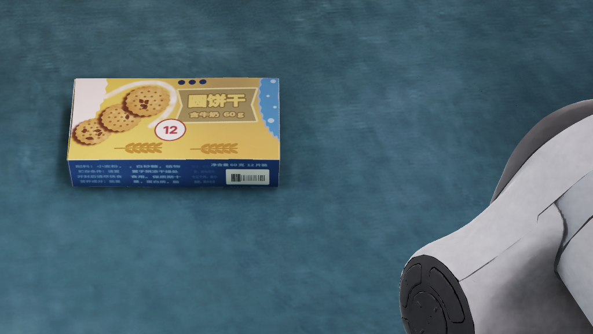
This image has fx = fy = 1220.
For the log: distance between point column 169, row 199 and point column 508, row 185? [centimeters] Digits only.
31.1
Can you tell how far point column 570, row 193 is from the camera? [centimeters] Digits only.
59.9
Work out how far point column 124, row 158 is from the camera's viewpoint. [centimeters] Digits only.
86.5
